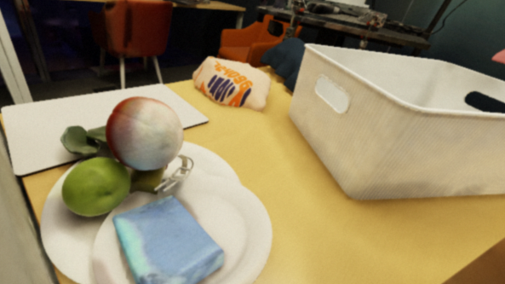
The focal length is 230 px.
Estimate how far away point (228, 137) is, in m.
0.437
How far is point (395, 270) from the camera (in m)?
0.266
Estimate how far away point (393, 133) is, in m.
0.279
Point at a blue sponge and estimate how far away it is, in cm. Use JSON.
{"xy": [151, 246], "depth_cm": 20.8}
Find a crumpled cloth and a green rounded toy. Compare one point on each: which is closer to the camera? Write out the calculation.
Crumpled cloth: at (219, 79), depth: about 54.8 cm
Green rounded toy: at (100, 174), depth: about 23.1 cm
Depths: 23.1 < 54.8
Closer: green rounded toy
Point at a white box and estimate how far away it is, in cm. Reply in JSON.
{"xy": [365, 127], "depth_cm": 31.5}
